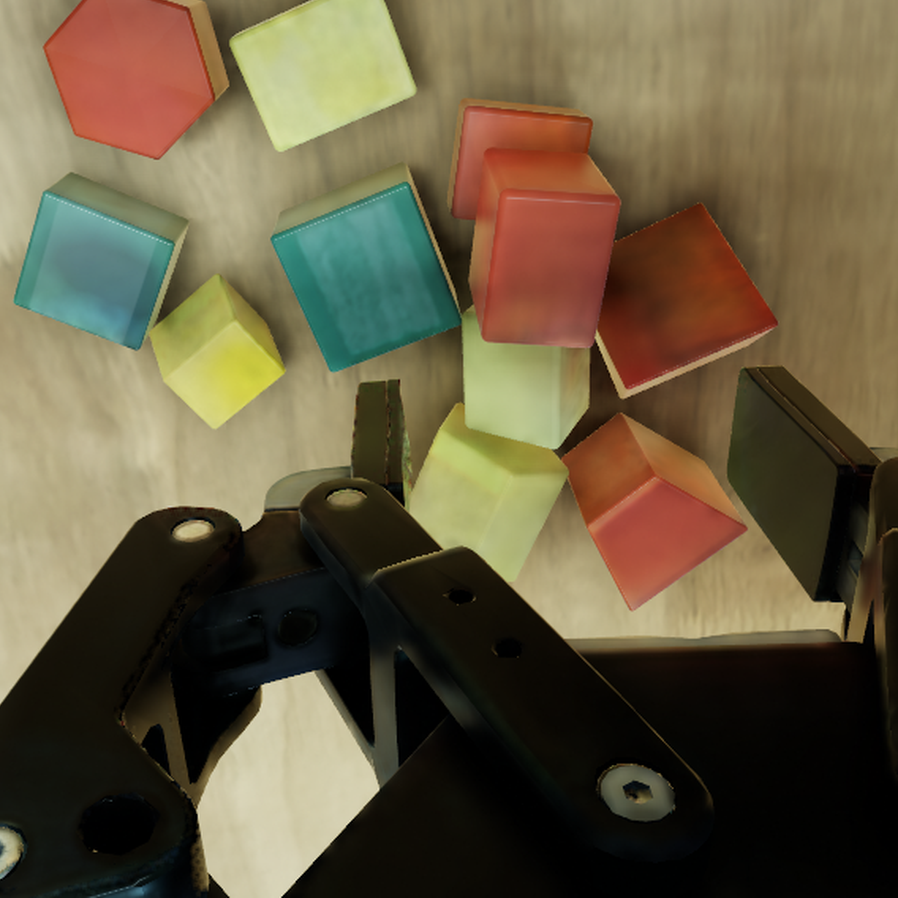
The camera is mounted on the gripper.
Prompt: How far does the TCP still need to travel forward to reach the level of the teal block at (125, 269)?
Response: 9.0 cm forward.

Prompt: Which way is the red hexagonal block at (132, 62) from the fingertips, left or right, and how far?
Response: About 8.8 cm to the left, I think.

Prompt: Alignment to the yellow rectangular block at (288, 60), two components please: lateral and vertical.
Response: Translate 5.2 cm to the left and 4.9 cm up.

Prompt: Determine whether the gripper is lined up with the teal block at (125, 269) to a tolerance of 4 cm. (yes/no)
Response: no

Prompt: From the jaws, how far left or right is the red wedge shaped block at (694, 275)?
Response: For the red wedge shaped block at (694, 275): 5.2 cm to the right.

